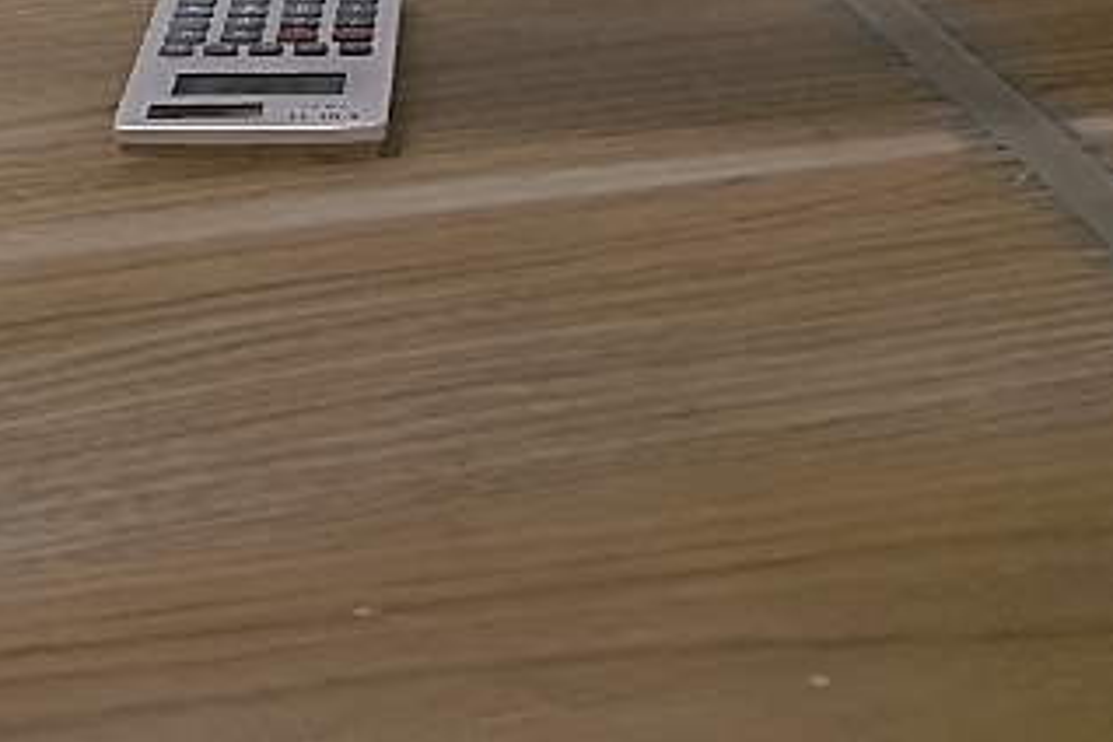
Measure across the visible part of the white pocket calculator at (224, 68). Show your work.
Actual size ≈ 5.5 cm
Endpoints: (133, 68), (392, 68)
Size in the image = 392 - 133 = 259 px
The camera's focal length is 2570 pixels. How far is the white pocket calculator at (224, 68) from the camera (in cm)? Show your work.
Distance from the camera = focal length * actual size / size in the image = 2570 * 5.5 / 259 = 54.6 cm
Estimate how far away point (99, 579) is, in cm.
37.5
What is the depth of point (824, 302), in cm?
45.5
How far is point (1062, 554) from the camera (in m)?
0.378
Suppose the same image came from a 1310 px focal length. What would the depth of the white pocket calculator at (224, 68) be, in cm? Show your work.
Distance from the camera = focal length * actual size / size in the image = 1310 * 5.5 / 259 = 27.8 cm
